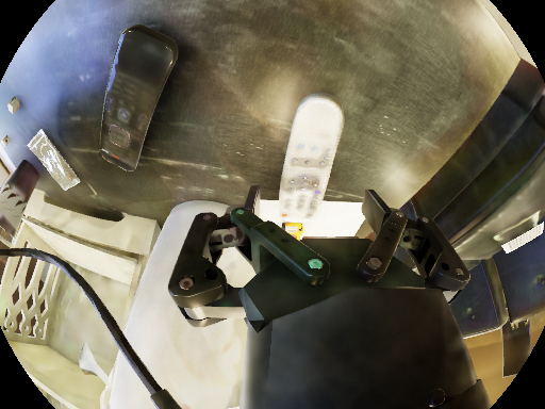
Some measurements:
**How far are the white remote located at [317, 157] and the black remote located at [142, 77] from each other?**
Approximately 15.6 cm

**How far are point [230, 243] and point [251, 207] from each other?**
Approximately 2.6 cm

**How far are point [247, 64] and point [238, 7] from each other?**
Approximately 4.5 cm

**How far are point [293, 362] and point [214, 180] from each other?**
Approximately 22.3 cm

**Let me know the depth of the black remote located at [142, 77].**
Approximately 10.9 cm

